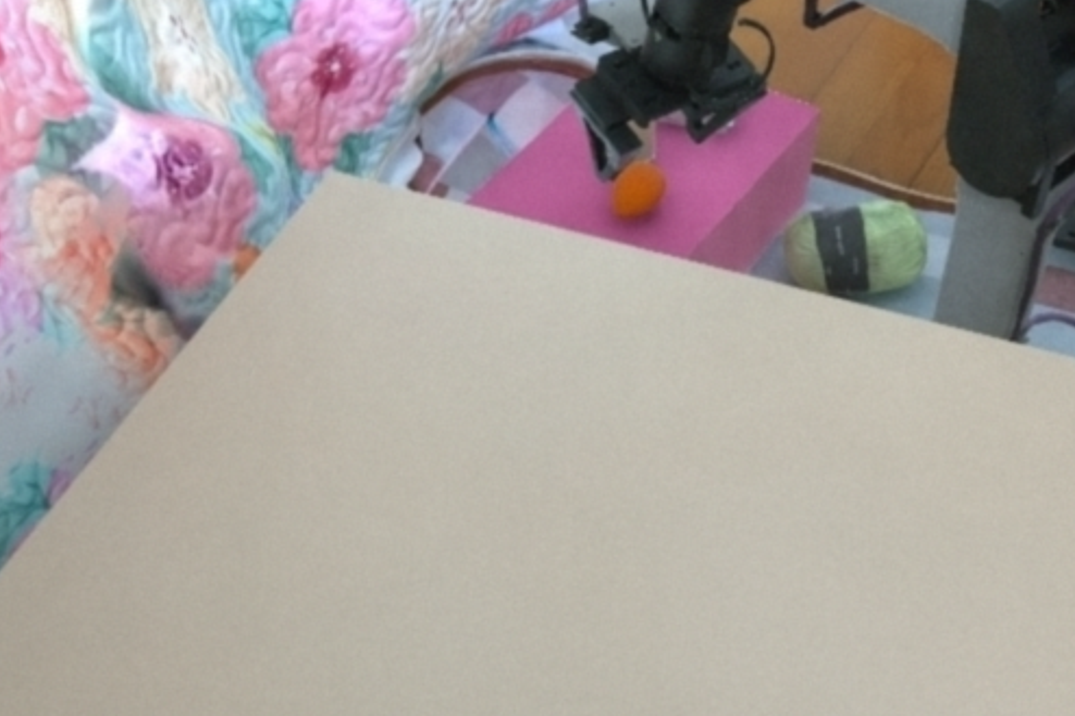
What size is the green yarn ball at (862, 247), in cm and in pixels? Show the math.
Actual size: about 12.1 cm
Opposite edges: (786, 260), (926, 238)
Apparent size = sqrt((926 - 786)^2 + (260 - 238)^2) = 142 px
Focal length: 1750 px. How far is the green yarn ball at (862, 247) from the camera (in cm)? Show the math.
Distance from the camera = focal length * actual size / apparent size = 1750 * 12.1 / 142 = 149.1 cm
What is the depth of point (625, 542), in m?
0.912
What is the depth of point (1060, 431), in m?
0.925
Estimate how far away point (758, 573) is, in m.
0.889
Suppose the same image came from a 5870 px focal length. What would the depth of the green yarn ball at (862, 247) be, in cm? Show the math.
Distance from the camera = focal length * actual size / apparent size = 5870 * 12.1 / 142 = 500.2 cm
